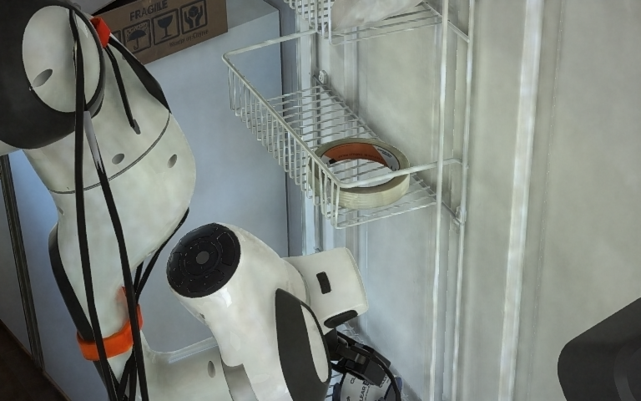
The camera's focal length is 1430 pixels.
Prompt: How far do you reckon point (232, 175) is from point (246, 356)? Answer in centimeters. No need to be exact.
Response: about 128 centimetres

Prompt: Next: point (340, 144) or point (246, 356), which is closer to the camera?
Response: point (246, 356)

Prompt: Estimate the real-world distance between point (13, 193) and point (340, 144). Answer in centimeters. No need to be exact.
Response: about 122 centimetres

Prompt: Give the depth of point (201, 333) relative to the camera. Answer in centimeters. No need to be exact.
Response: about 256 centimetres

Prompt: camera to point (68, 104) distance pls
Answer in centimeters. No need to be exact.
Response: about 90 centimetres

